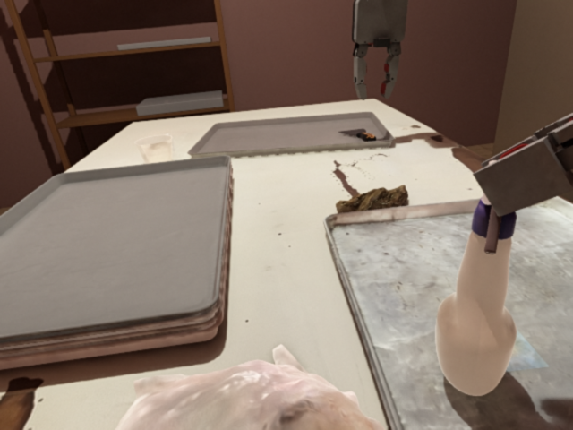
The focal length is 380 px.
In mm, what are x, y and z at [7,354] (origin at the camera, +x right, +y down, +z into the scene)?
(-333, 166, 451)

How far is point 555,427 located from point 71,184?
1072 millimetres

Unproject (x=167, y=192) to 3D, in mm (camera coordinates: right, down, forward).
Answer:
(-278, -54, 885)

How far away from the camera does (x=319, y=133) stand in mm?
1391

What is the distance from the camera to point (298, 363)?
1.401 ft

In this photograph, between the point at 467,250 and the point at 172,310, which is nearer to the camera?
the point at 467,250

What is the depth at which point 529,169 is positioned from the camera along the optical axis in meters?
0.233

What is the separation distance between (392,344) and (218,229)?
0.369 metres

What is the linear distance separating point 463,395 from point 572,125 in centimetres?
29.1

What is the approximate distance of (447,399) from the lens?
38.2 cm

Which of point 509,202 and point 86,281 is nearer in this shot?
point 509,202

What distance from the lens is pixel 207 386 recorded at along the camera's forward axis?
308 millimetres

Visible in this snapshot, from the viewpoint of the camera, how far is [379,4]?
1025 millimetres

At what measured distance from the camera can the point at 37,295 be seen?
1.802ft

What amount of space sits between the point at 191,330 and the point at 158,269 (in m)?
0.156

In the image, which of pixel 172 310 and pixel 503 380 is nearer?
pixel 503 380

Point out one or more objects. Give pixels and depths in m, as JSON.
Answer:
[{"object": "beige long-necked container", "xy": [483, 315], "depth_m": 0.338}, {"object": "grey tray", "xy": [287, 141], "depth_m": 1.325}]

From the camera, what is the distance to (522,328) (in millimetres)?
459
